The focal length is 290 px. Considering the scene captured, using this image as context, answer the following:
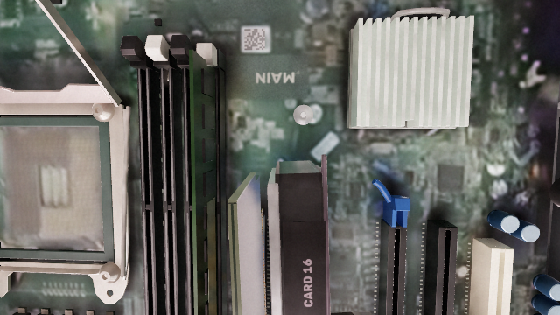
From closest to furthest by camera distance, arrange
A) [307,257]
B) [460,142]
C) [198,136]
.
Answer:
[307,257] < [198,136] < [460,142]

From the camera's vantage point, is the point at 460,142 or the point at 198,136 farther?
the point at 460,142

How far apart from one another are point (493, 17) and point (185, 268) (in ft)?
0.576

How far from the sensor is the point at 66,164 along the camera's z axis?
0.134 metres

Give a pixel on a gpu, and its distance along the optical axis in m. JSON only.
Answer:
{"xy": [288, 220], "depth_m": 0.053}

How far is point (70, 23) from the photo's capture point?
0.133 m

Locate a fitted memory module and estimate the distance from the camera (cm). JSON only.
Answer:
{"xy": [200, 207], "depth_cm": 10.7}

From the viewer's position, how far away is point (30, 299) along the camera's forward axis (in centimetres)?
14.4

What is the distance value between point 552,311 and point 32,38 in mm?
257

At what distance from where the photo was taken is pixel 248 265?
71 mm

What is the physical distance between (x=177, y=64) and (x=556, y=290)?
18.1cm

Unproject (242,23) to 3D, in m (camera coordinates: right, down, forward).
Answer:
(-0.016, -0.059, 0.128)

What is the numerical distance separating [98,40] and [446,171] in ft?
0.548

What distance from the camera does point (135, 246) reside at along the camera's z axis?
0.455 ft

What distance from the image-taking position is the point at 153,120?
0.127m

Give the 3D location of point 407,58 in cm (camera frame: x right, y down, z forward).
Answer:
(4.7, -3.7, 10.7)

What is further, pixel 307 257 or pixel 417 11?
pixel 417 11

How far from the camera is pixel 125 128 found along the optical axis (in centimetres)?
12.3

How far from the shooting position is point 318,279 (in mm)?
53
